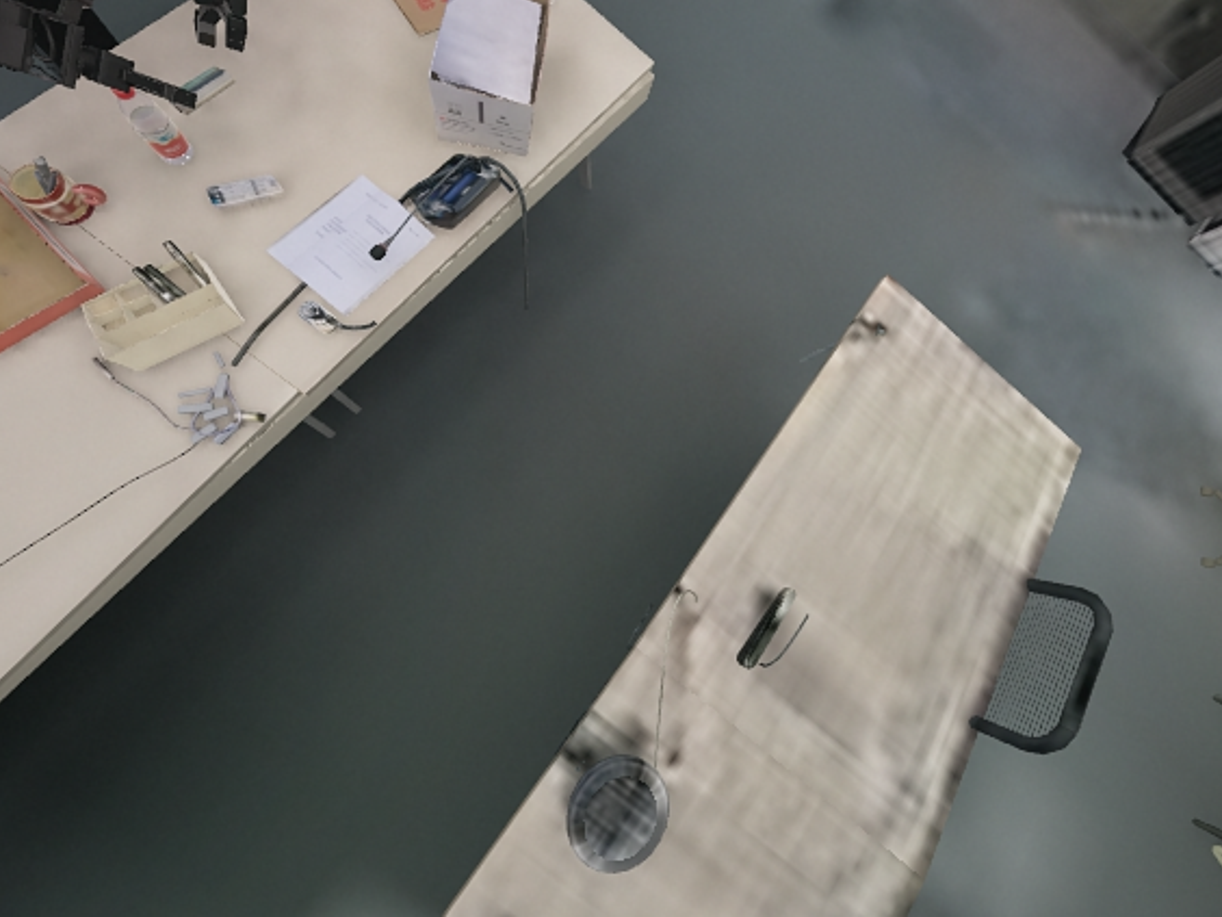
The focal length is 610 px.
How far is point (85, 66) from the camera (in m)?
0.979
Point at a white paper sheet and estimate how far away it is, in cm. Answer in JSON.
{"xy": [347, 263], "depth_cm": 141.3}
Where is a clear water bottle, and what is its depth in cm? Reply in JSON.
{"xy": [161, 139], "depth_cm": 127.3}
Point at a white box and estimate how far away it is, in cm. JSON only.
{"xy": [482, 48], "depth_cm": 140.2}
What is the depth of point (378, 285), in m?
1.430
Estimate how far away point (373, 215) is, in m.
1.447
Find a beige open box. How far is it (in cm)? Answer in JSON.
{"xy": [167, 332], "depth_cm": 119.6}
